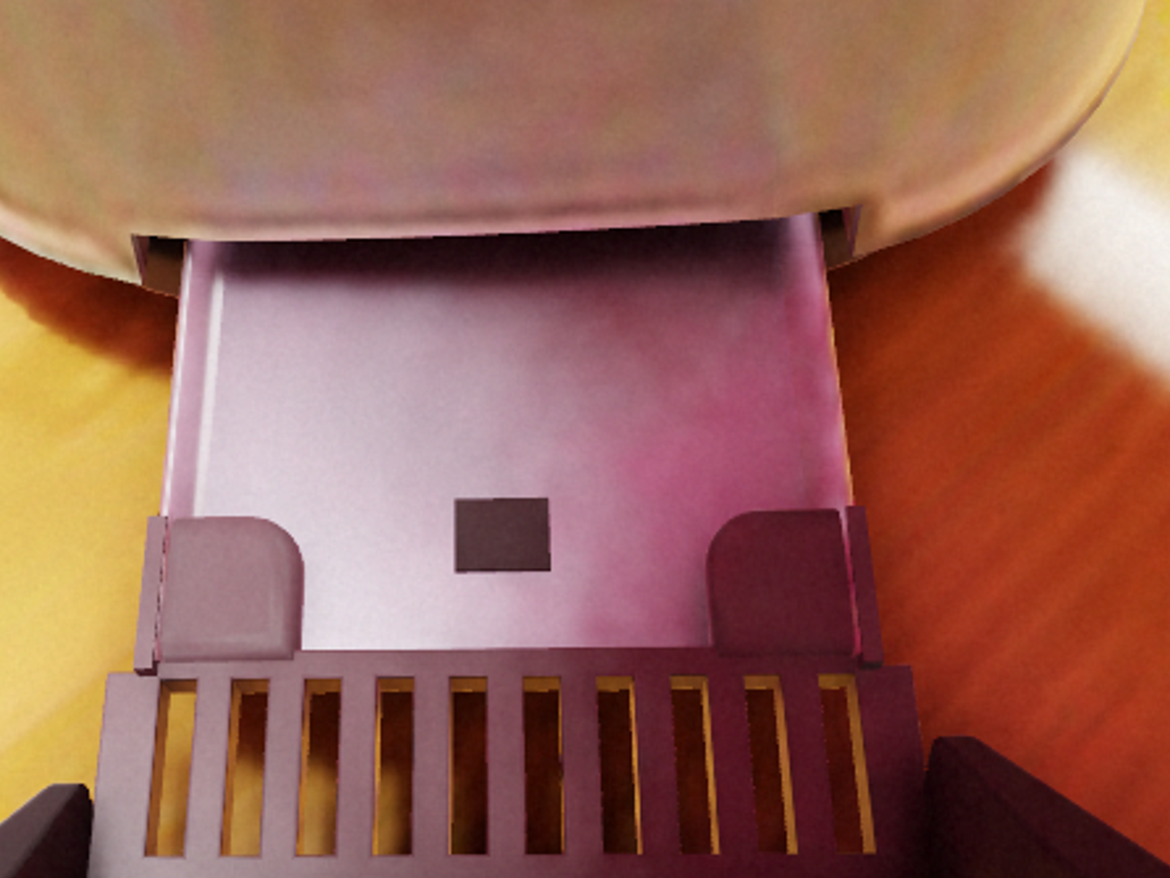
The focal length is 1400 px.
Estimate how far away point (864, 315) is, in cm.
15.4
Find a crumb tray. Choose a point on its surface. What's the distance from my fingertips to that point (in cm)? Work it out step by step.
Where the fingertips would meet: pixel (505, 815), depth ≈ 11.4 cm
Crumb tray: pixel (607, 423), depth ≈ 12.8 cm
Forward = object depth - fingertip depth = 12.8 - 11.4 = 1.4 cm
Right of the fingertips ≈ 1.0 cm
Down from the fingertips ≈ -3.3 cm
Total distance = √(forward² + right² + down²) = √(1.4² + 1.0² + (-3.3)²) = 3.7 cm
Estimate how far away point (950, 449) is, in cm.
14.7
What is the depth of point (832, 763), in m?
0.133
